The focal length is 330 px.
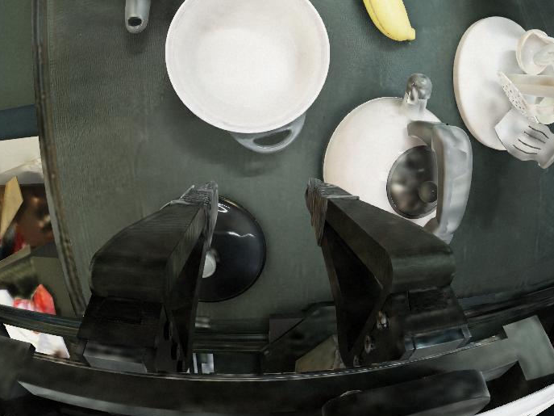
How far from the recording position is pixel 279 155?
0.964 ft

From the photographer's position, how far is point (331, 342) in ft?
1.082

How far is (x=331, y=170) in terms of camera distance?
0.884 feet

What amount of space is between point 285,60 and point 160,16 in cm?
11.6

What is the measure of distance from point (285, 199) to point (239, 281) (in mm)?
93

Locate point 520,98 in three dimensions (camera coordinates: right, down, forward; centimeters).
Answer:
(21.3, -8.5, 22.4)

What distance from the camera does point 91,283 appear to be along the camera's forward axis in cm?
6.9

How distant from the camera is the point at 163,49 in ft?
0.827

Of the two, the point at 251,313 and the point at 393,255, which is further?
the point at 251,313

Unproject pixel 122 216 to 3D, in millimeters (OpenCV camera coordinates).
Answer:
(-151, 10, 302)

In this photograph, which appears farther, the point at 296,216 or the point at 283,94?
the point at 296,216

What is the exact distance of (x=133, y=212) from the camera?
30.1cm

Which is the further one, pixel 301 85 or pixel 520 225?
pixel 520 225

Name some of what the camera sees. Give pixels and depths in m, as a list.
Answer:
- toy slotted turner (510, 129): 0.276 m
- white pot (231, 80): 0.265 m
- white kettle (385, 125): 0.237 m

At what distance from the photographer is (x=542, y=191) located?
0.336 meters

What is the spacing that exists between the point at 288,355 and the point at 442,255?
1.001ft

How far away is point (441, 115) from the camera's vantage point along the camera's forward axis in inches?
11.55

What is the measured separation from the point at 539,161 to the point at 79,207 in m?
0.451
